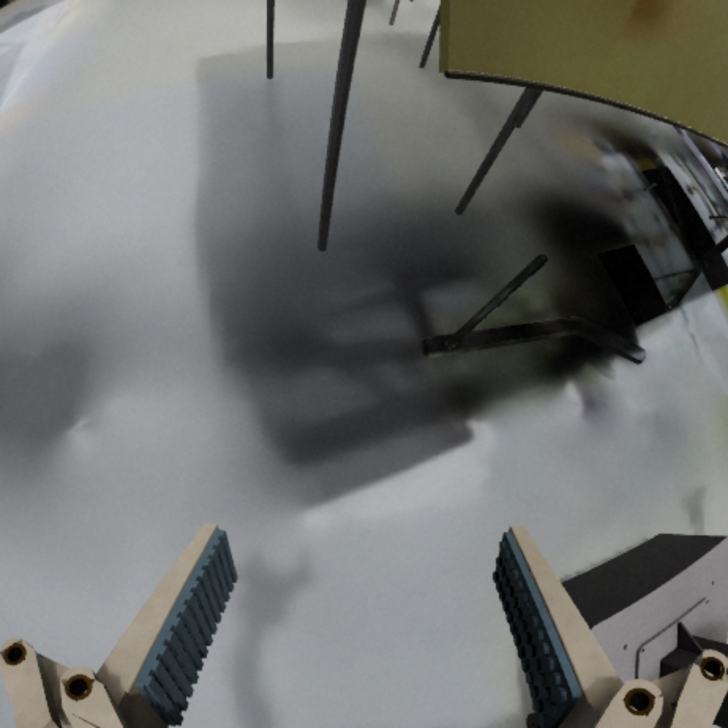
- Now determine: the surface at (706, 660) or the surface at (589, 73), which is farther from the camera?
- the surface at (589, 73)
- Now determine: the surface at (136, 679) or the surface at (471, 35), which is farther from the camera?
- the surface at (471, 35)
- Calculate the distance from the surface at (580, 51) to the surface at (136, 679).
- 245 mm
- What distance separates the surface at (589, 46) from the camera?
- 111 mm
